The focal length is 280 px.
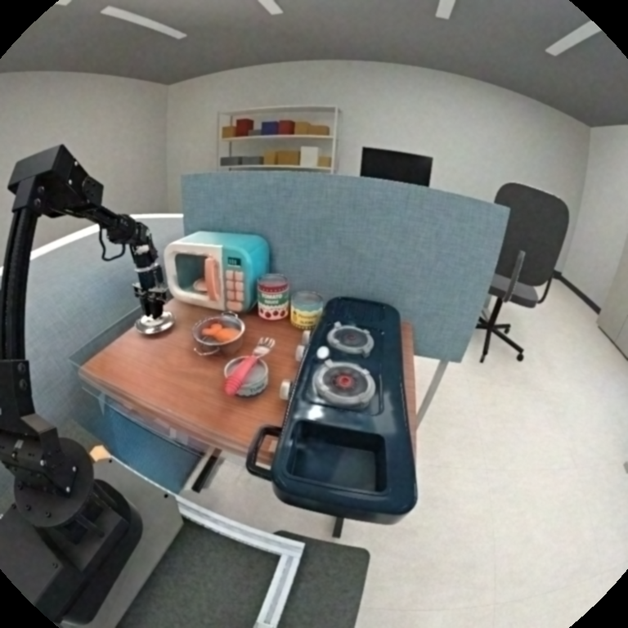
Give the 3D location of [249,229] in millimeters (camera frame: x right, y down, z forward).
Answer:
(-150, -197, 618)

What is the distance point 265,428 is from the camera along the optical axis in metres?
0.302

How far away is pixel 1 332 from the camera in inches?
4.68

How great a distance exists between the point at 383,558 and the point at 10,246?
43.39 inches

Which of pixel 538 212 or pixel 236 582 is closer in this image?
pixel 236 582

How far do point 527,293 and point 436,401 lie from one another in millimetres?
951

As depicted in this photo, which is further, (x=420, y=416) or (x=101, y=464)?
(x=420, y=416)

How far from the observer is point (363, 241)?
56.8 centimetres

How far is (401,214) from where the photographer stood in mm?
520

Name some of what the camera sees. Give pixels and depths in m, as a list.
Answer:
- silver lid [159, 326]: 0.499 m
- fork [235, 380]: 0.361 m
- dark blue toy stove [329, 471]: 0.287 m
- pineapple can [312, 309]: 0.543 m
- silver pot [226, 322]: 0.528 m
- tomato sauce can [278, 289]: 0.550 m

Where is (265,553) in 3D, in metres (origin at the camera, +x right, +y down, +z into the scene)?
(-0.055, 0.270, 0.230)

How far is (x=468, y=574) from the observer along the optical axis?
1.758 feet

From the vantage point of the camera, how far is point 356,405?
13.39 inches

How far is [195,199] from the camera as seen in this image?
61.1cm

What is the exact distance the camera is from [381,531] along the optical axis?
2.387 ft

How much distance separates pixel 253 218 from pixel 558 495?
1612mm

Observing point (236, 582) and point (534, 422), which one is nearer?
point (236, 582)

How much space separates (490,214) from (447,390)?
1.139 meters
